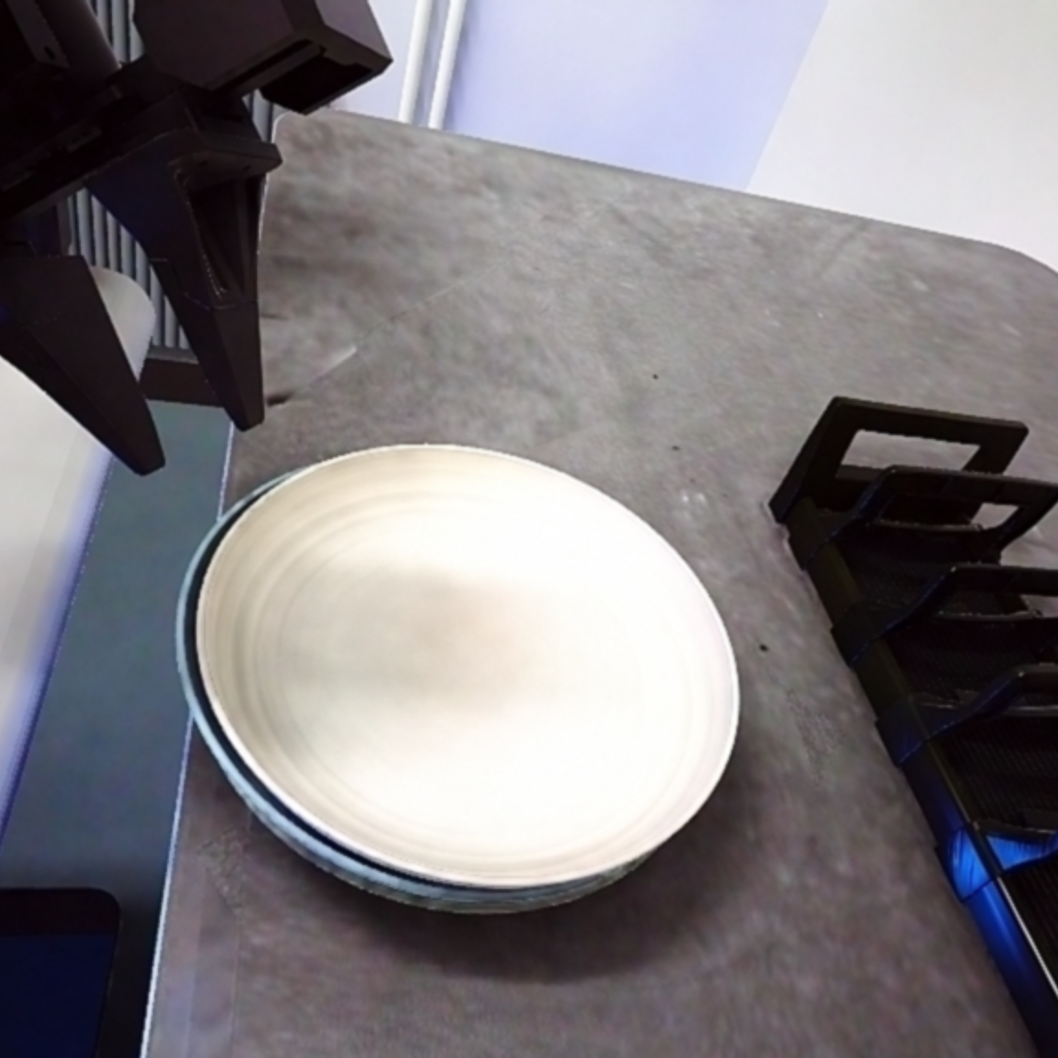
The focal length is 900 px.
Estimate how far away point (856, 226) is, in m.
0.861
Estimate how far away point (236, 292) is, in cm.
25.4
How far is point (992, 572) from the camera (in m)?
0.390
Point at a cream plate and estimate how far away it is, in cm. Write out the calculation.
Pixel: (357, 625)
Edge pixels: (203, 578), (731, 754)
Apparent span = sqrt((731 - 203)^2 + (754 - 578)^2) = 557 px
True span: about 19.7 cm
Depth = focal length * true span / apparent span = 900 * 19.7 / 557 = 31.8 cm
